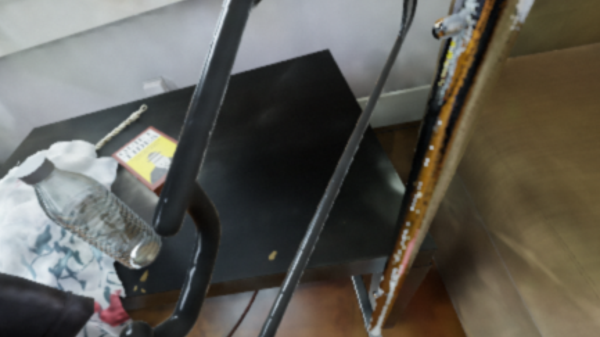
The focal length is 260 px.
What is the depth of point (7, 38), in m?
0.815
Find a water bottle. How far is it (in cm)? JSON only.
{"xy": [76, 190], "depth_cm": 27.2}
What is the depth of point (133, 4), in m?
0.745
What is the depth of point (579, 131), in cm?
34.8
